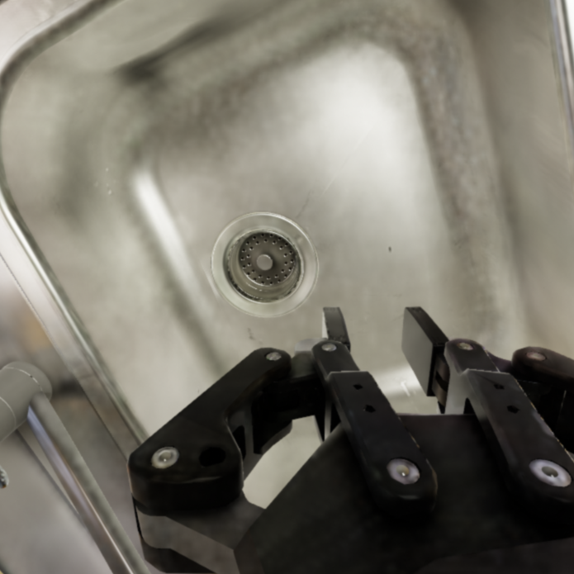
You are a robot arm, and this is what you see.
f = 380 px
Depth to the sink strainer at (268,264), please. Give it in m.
~0.421 metres

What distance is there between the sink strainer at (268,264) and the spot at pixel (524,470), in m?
~0.364 metres

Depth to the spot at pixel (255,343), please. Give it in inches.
~17.4 inches

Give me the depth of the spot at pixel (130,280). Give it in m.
~0.359 metres

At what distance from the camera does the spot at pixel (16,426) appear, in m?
~0.281 metres

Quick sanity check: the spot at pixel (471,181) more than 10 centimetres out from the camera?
Yep

